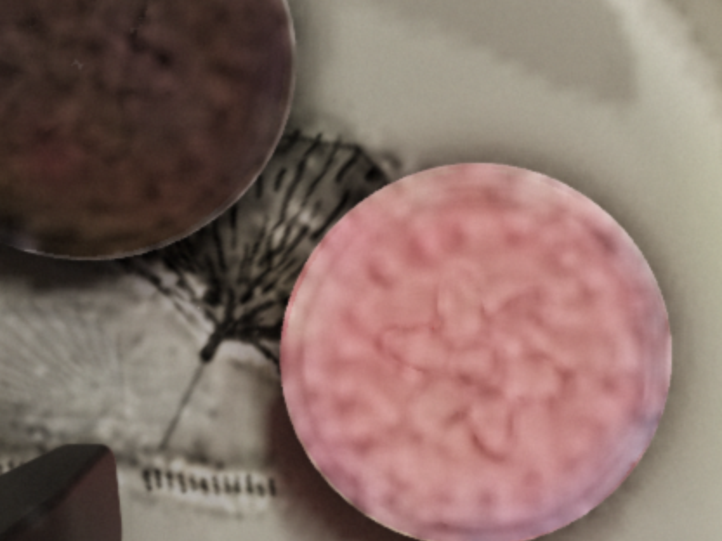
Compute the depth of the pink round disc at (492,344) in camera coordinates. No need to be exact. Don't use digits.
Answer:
Fourteen centimetres.
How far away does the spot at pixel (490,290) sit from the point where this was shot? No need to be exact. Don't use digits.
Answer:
Fourteen centimetres.
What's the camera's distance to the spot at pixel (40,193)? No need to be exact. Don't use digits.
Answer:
Fourteen centimetres.
